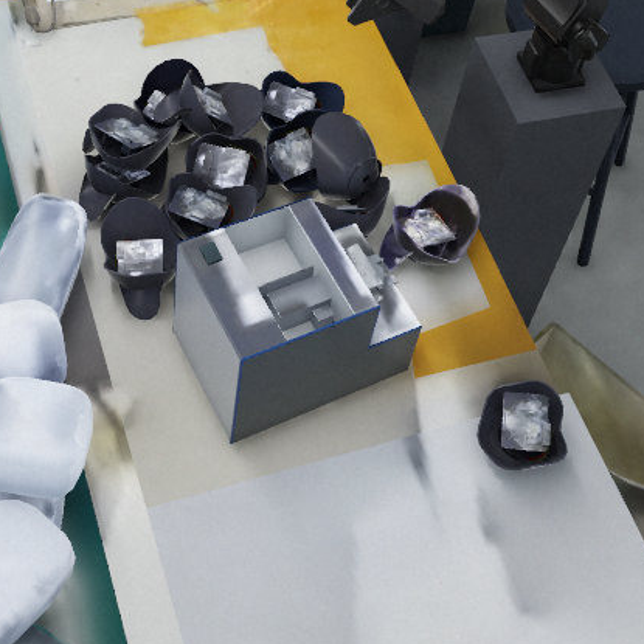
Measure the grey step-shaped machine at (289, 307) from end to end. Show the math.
Physical size: about 20.1 cm
Endpoints: (183, 352), (386, 267)
Size in pixels = sqrt((386 - 183)^2 + (352 - 267)^2) = 220 px
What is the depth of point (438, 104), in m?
2.49
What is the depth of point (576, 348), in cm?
177.5
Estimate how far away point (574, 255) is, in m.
2.30
